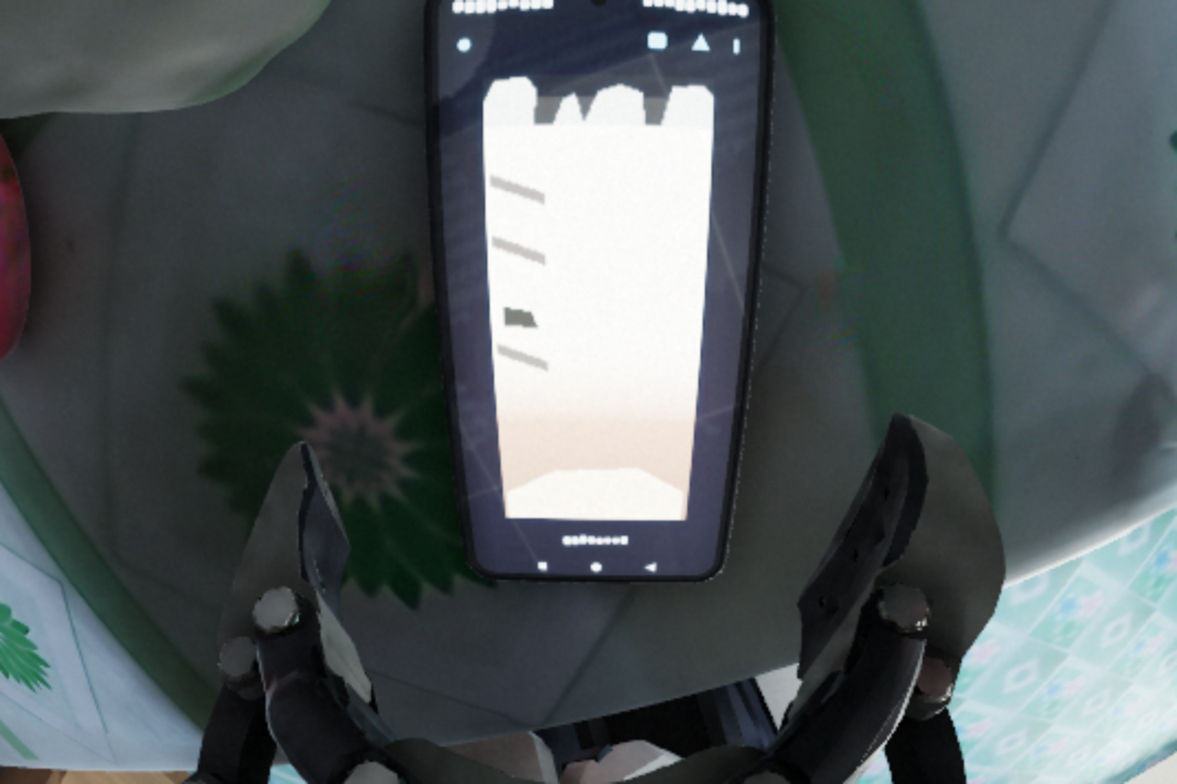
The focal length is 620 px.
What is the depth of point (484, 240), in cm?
13.2
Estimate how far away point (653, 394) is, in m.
0.150
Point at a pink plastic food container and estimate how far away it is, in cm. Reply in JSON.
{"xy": [9, 262], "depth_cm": 12.3}
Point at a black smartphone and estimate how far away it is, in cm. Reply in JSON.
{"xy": [607, 444], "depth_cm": 15.7}
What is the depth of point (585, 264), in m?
0.135
